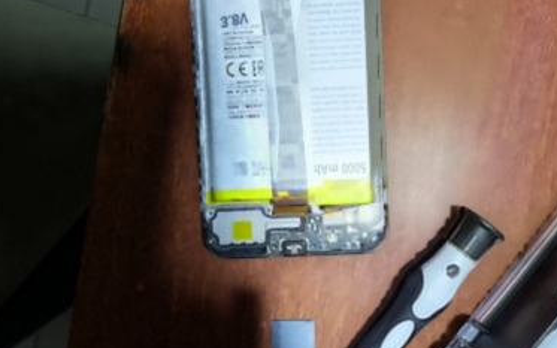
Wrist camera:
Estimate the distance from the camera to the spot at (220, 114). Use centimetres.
17.9 cm

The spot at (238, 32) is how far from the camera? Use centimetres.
17.8 cm

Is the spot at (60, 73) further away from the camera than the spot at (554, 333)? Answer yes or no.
yes

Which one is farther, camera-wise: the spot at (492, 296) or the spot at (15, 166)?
the spot at (15, 166)

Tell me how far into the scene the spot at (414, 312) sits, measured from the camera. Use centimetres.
15.9 cm

